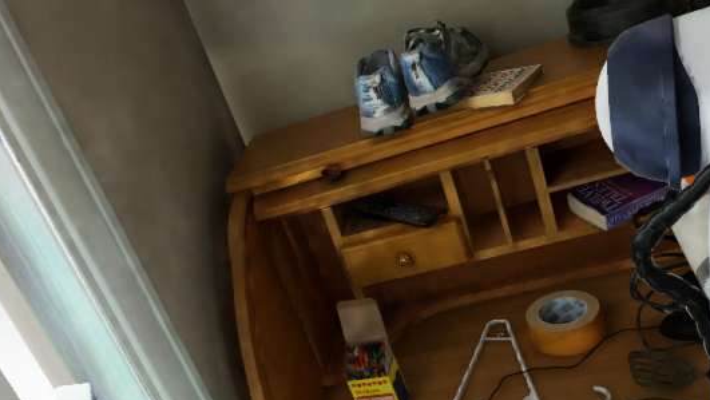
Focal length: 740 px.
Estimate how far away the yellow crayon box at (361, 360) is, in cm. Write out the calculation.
True span ≈ 8.4 cm
Opposite edges: (345, 367), (392, 350)
Span in pixels = √((392 − 345)² + (367 − 350)²) = 50 px
Distance from the camera = focal length × true span ÷ span in pixels = 740 × 8.4 ÷ 50 = 124.3 cm
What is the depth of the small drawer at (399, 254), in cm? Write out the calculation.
True span ≈ 20.8 cm
Opposite edges: (347, 267), (465, 238)
Span in pixels = √((465 − 347)² + (267 − 238)²) = 122 px
Distance from the camera = focal length × true span ÷ span in pixels = 740 × 20.8 ÷ 122 = 126.2 cm
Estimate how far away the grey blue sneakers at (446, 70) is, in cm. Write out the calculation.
True span ≈ 12.5 cm
Opposite edges: (430, 20), (457, 101)
Span in pixels = √((457 − 430)² + (101 − 20)²) = 85 px
Distance from the camera = focal length × true span ÷ span in pixels = 740 × 12.5 ÷ 85 = 108.8 cm
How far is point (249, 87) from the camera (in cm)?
144.5
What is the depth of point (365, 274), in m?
1.306
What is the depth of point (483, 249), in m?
1.267
